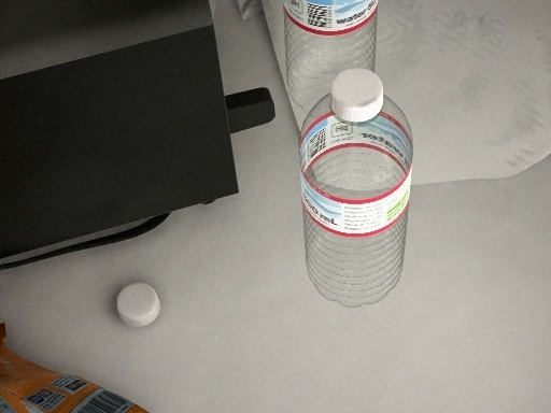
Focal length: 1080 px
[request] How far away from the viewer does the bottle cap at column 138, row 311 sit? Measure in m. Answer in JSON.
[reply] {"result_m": 0.695}
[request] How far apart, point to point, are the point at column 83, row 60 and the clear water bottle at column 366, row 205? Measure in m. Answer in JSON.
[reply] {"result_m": 0.170}
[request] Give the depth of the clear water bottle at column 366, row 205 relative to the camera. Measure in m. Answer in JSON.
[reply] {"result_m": 0.587}
